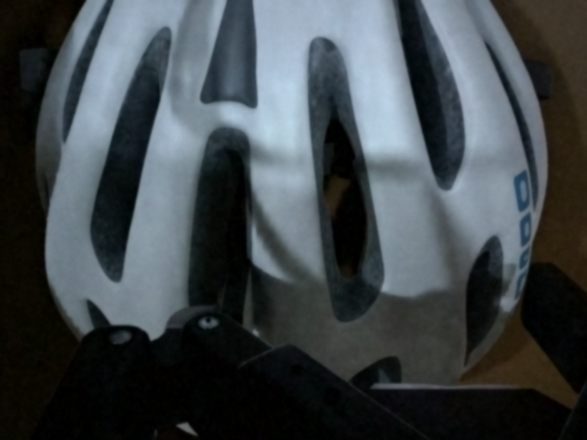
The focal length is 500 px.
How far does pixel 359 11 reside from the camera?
134mm

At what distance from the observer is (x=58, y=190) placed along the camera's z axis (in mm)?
165

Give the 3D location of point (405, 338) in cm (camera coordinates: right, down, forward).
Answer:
(3.5, 3.7, 15.7)

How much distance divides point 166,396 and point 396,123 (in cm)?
8.9

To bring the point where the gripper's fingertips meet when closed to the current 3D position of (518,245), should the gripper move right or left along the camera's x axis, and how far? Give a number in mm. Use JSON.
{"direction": "right", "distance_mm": 45}

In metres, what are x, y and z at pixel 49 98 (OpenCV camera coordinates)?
(-0.086, -0.043, 0.177)

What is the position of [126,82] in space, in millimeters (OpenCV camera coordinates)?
(-50, -41, 150)

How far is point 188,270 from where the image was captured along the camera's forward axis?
15.5 cm

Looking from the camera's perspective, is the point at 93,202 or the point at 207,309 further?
the point at 93,202

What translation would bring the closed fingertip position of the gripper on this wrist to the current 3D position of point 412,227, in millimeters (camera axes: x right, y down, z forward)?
(4, -15, -29)

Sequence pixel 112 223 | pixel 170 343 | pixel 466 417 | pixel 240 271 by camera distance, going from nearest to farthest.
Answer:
pixel 466 417 < pixel 170 343 < pixel 240 271 < pixel 112 223

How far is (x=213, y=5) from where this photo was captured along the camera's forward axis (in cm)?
13.8

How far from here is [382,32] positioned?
134 mm

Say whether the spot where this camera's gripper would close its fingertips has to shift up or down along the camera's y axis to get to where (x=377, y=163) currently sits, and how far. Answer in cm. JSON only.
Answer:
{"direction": "up", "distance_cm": 3.3}

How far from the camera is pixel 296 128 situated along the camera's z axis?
0.451ft

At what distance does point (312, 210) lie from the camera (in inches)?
5.59

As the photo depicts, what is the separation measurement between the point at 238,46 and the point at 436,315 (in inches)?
3.83

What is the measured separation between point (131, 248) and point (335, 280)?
0.211 ft

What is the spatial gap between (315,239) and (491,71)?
0.073m

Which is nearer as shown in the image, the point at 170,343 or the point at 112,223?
the point at 170,343

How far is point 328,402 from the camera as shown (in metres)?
0.081

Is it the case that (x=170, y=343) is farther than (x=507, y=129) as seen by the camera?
No

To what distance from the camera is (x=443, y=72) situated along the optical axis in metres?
0.149

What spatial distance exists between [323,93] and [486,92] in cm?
4.9

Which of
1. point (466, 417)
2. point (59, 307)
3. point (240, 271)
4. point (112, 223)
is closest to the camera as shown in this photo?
point (466, 417)

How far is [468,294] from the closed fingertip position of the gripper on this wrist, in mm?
40

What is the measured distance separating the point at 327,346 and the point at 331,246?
0.031m
